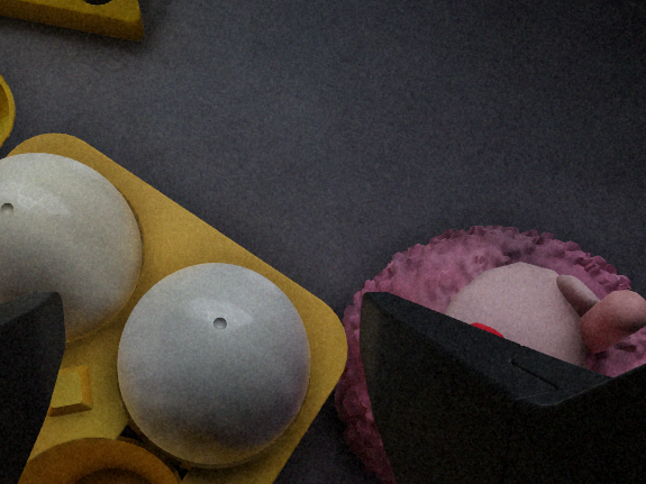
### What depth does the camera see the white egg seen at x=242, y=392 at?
11.6 cm.

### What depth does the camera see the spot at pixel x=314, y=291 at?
17.8 cm.

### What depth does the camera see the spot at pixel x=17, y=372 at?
8.8 cm.

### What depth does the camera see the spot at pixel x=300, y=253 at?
18.1 cm.

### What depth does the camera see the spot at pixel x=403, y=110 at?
19.7 cm.

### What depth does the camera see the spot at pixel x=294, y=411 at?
13.2 cm.

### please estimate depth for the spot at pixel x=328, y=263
18.1 cm.

